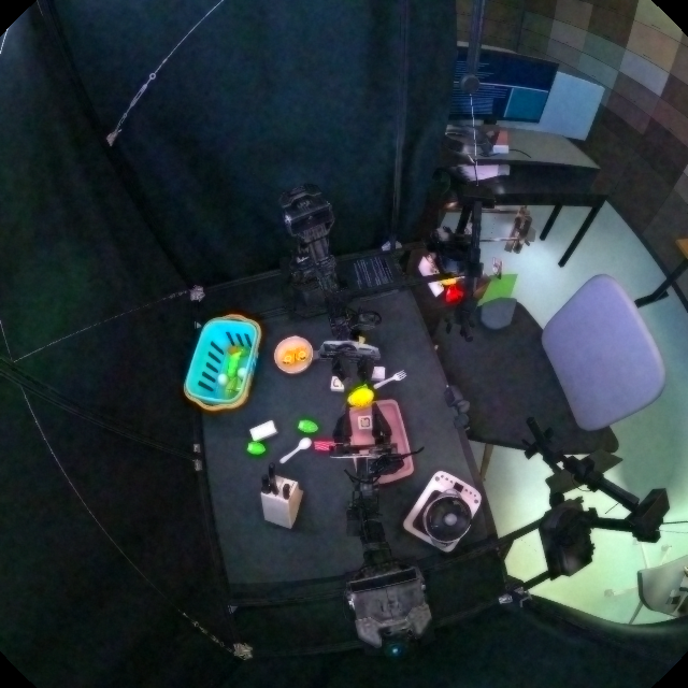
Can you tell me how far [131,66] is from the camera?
384 millimetres

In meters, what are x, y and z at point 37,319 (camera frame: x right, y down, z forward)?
(-0.480, -0.038, 0.331)

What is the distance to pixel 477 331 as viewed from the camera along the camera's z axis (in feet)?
4.02

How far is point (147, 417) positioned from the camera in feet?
2.04

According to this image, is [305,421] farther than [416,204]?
No

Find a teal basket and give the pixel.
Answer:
[191, 388]

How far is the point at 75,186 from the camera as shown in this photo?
432 millimetres

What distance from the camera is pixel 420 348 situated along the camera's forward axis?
3.144 ft

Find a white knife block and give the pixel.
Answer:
(278,506)

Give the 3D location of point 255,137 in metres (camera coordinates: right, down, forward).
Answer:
(-0.226, -0.528, 0.671)

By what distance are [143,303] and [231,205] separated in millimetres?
382

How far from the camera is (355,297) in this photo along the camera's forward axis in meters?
1.05

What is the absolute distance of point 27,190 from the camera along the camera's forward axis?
0.29 m

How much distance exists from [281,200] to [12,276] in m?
0.54

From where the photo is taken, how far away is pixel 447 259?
1028mm

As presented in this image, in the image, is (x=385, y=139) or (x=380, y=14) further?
(x=385, y=139)

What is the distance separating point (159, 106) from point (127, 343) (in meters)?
0.56

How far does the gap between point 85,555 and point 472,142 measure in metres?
1.82

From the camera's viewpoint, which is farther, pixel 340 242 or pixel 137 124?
pixel 340 242
